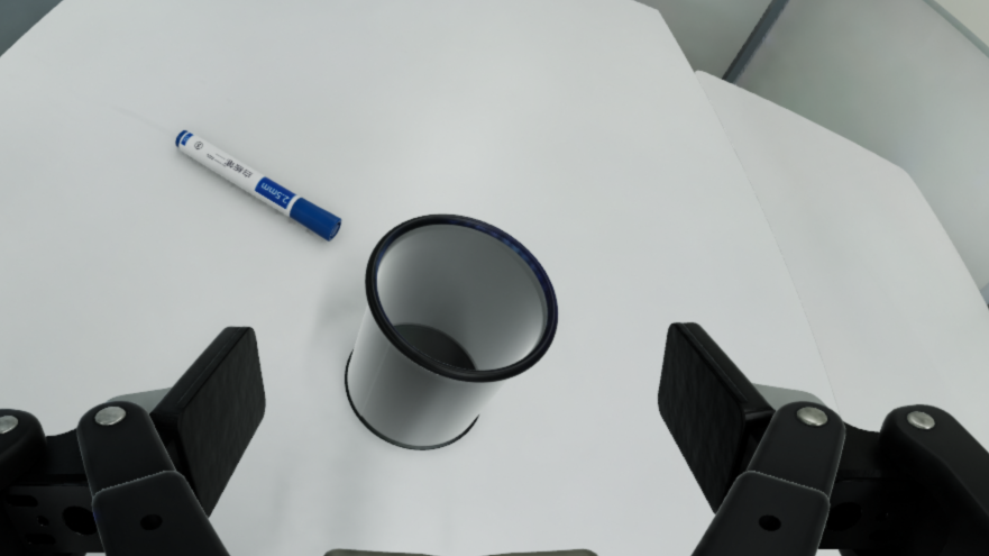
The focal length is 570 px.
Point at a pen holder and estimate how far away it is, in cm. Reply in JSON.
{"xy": [468, 302], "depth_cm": 32.1}
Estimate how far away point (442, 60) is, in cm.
57.7
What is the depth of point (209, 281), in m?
0.32
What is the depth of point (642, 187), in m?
0.53
